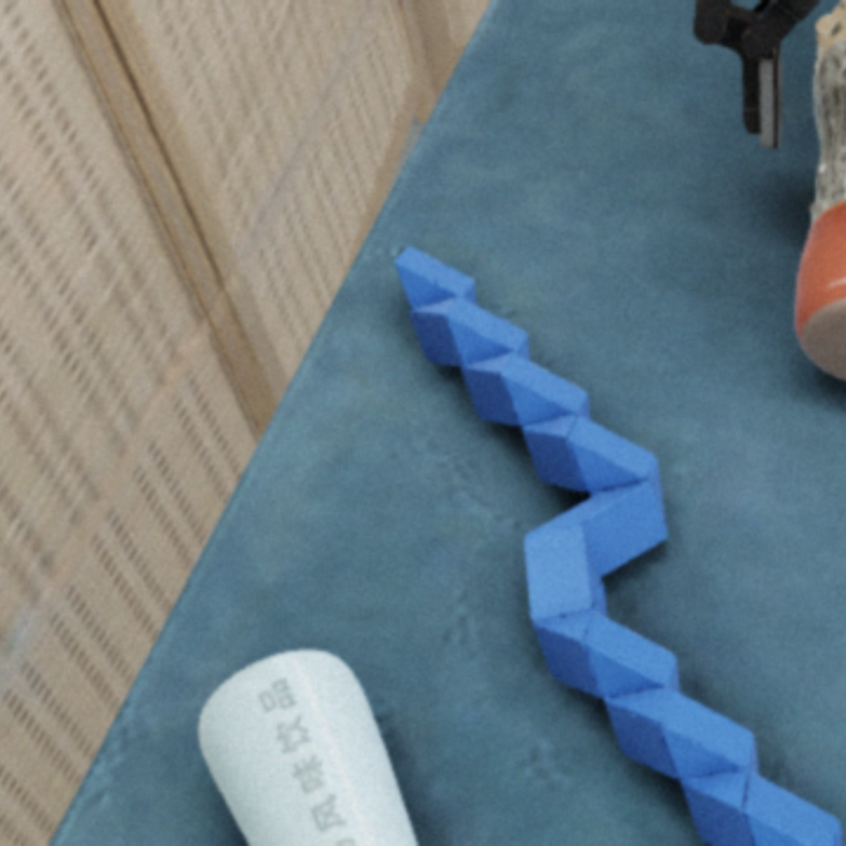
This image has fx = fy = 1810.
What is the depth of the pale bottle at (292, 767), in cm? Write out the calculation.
Real span ≈ 5.6 cm
Endpoints: (221, 791), (380, 738)
Apparent span = √((380 − 221)² + (791 − 738)²) = 168 px
Distance = focal length × real span ÷ apparent span = 1810 × 5.6 ÷ 168 = 60.3 cm
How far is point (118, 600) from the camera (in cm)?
139.2
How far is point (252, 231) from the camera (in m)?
1.46
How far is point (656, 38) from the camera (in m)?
0.83
